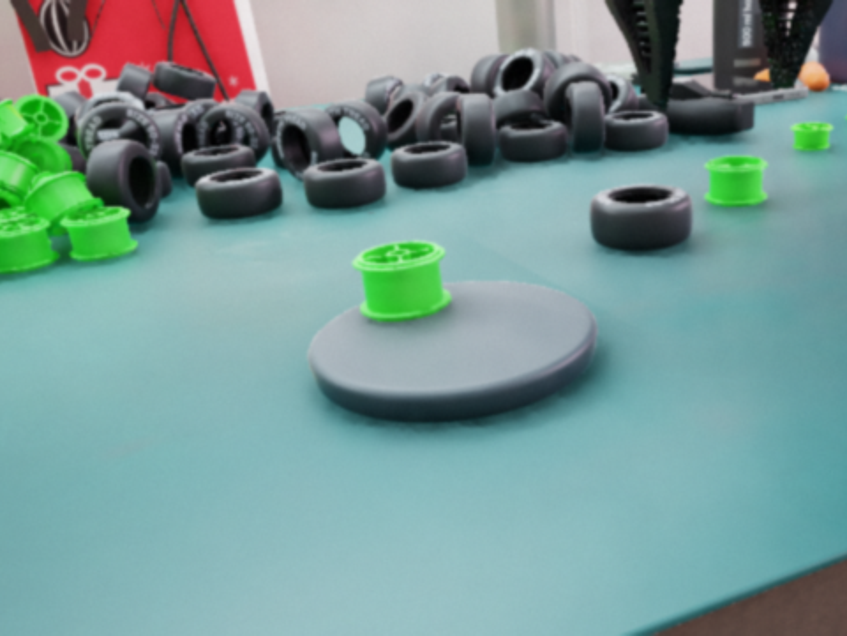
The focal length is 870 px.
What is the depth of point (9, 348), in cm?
35.6
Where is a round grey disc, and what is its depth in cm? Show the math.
Pixel: (493, 361)
Opposite edges: (310, 370), (596, 334)
Size in pixels = √((596 - 310)² + (370 - 334)²) = 288 px
Physical size ≈ 9.6 cm
Distance = focal length · physical size / size in pixels = 870 · 9.6 / 288 = 29.0 cm
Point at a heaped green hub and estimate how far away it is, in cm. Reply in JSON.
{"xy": [94, 227], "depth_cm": 46.1}
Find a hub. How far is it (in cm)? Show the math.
Pixel: (745, 175)
Opposite edges: (709, 181), (761, 181)
Size in pixels = 761 - 709 = 52 px
Physical size ≈ 2.8 cm
Distance = focal length · physical size / size in pixels = 870 · 2.8 / 52 = 46.8 cm
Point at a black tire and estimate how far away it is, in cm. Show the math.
Pixel: (256, 200)
Opposite edges: (195, 199), (282, 188)
Size in pixels = √((282 - 195)² + (199 - 188)²) = 88 px
Physical size ≈ 5.1 cm
Distance = focal length · physical size / size in pixels = 870 · 5.1 / 88 = 50.4 cm
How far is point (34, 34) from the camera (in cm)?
73.6
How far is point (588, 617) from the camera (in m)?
0.187
